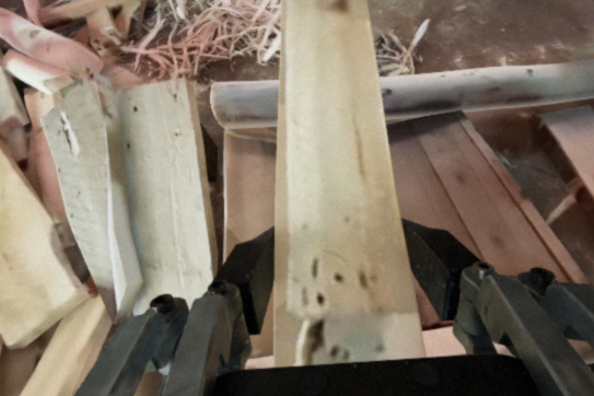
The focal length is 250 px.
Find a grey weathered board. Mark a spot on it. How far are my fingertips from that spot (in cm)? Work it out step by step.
Where the fingertips would meet: at (336, 224), depth ≈ 13.6 cm
Grey weathered board: at (69, 136), depth ≈ 23.7 cm
Forward = object depth - fingertip depth = 23.7 - 13.6 = 10.1 cm
Right of the fingertips ≈ -25.1 cm
Down from the fingertips ≈ -7.9 cm
Total distance = √(forward² + right² + down²) = √(10.1² + (-25.1)² + (-7.9)²) = 28.2 cm
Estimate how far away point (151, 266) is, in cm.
22.4
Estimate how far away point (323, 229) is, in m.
0.115
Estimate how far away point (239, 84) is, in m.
0.235
